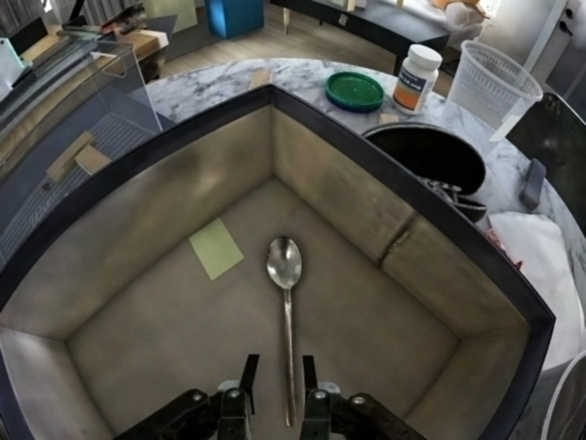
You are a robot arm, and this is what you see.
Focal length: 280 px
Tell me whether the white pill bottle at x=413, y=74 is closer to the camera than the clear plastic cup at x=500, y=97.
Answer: no
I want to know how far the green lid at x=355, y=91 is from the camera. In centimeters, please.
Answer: 36.8 cm
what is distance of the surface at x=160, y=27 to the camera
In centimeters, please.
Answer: 85.7 cm
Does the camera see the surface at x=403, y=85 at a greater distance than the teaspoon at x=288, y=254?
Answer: yes
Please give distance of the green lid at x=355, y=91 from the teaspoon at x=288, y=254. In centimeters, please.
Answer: 27.0 cm
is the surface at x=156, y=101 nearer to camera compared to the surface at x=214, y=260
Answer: no
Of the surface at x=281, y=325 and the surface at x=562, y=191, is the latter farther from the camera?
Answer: yes
